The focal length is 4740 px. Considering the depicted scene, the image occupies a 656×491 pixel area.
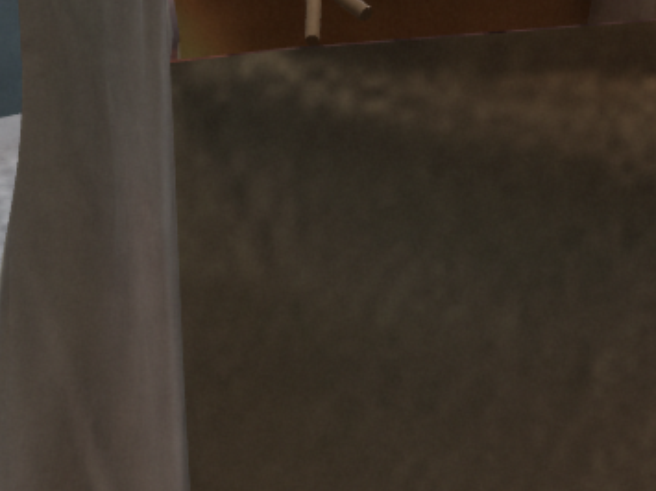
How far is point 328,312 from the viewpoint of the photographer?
77.0 cm

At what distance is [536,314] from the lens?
0.778 meters

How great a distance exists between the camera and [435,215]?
769 millimetres

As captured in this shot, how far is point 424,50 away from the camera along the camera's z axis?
2.496 ft

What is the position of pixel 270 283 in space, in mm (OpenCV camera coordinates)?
(-9, 6, 766)

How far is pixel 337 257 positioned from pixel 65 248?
0.753 ft

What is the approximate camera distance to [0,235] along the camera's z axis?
1428mm

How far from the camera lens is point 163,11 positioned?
0.827 metres

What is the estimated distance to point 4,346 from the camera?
103.4cm

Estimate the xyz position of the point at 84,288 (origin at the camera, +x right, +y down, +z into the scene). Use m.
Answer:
(-0.050, 0.009, 0.973)

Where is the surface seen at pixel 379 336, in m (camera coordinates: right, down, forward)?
(0.008, 0.015, 0.773)

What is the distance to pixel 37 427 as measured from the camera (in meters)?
0.990

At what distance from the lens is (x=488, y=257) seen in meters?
0.773
